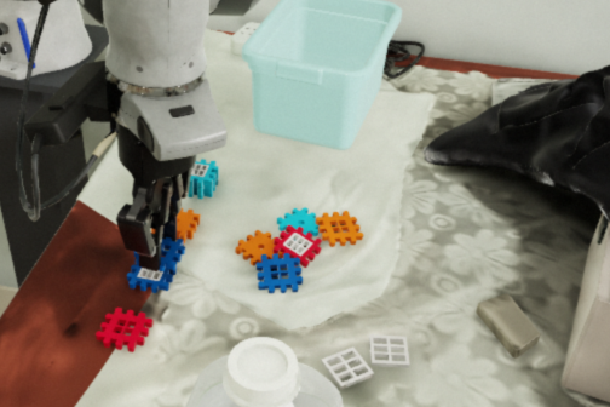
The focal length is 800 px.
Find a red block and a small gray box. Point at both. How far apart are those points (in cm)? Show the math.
Red block: pixel (134, 332), depth ≈ 79.3 cm
Small gray box: pixel (507, 330), depth ≈ 79.6 cm
Gap across the image ≈ 37.0 cm
Depth gap = 79.6 - 79.3 = 0.3 cm
Total distance = √(gap across the image² + depth gap²) = √(37.0² + 0.3²) = 37.0 cm
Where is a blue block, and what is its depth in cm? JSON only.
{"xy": [288, 284], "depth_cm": 85.1}
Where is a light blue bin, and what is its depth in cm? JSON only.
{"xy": [324, 58], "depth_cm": 120.0}
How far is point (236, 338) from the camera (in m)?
0.80
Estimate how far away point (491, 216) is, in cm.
96.0
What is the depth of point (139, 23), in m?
0.63
